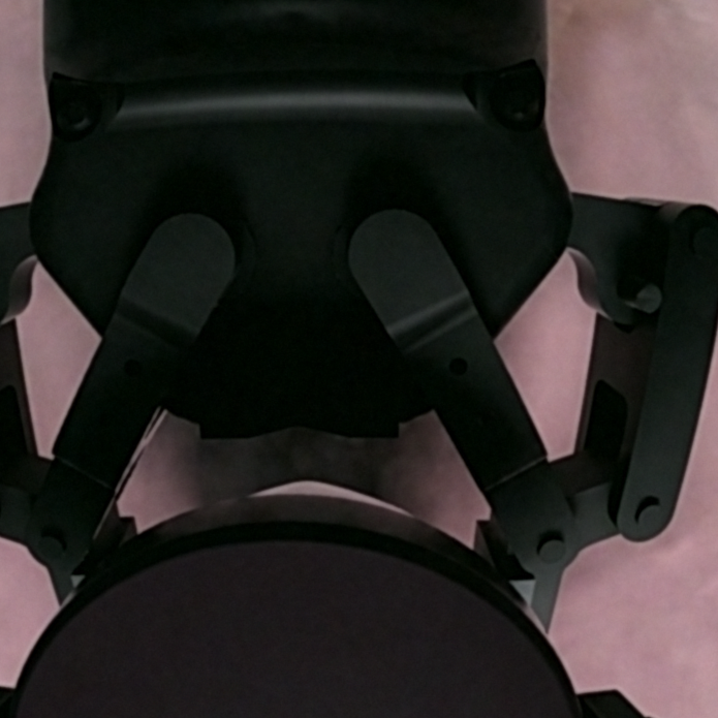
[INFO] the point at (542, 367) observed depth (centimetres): 16.1
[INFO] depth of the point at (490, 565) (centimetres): 7.8
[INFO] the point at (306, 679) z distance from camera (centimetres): 6.4
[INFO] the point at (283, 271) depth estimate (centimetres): 8.8
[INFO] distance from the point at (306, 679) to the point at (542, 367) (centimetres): 11.6
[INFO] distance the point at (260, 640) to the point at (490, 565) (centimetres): 3.2
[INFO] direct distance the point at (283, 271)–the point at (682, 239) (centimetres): 6.1
